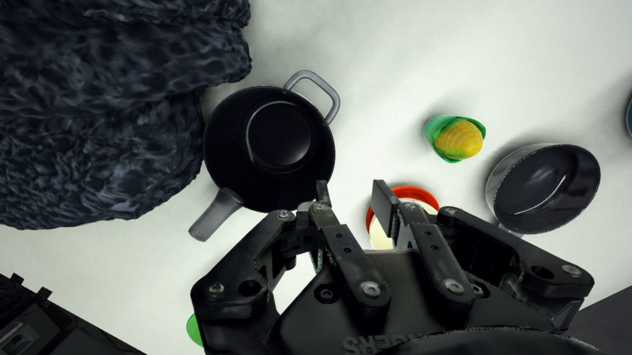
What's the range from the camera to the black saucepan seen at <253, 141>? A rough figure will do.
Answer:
Roughly 30 centimetres.
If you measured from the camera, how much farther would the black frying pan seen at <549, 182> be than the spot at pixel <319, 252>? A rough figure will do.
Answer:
Roughly 21 centimetres.
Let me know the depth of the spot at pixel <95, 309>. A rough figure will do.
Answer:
Roughly 41 centimetres.
